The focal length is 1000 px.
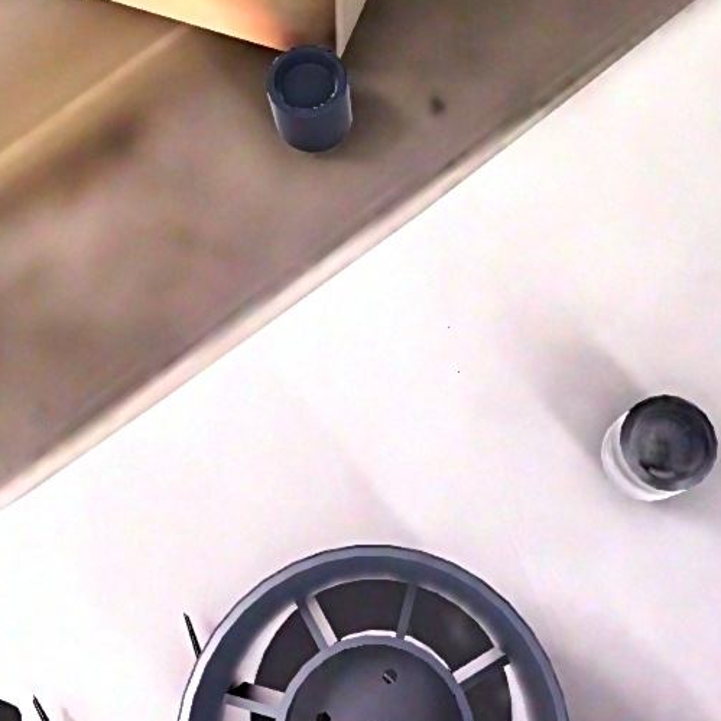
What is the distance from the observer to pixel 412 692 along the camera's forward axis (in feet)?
0.531

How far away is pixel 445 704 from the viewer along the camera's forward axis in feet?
0.529

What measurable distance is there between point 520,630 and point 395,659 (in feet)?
0.082

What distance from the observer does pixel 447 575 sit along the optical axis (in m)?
0.150

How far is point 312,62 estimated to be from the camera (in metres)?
0.209

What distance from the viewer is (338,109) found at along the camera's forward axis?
206mm

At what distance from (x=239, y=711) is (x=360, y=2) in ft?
0.494

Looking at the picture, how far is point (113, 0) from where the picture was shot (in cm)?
23.1

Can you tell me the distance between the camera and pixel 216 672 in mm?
151

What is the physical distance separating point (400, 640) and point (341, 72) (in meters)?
0.114

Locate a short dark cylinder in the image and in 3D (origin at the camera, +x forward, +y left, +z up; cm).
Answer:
(314, 119), at (20.4, 1.0, 5.0)

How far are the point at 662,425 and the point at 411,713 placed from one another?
0.071m

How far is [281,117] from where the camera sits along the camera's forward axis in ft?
0.683

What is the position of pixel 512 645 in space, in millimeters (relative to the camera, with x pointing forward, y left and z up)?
(151, -23, -42)

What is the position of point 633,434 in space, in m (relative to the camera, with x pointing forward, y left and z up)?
(0.188, -0.051, -0.014)
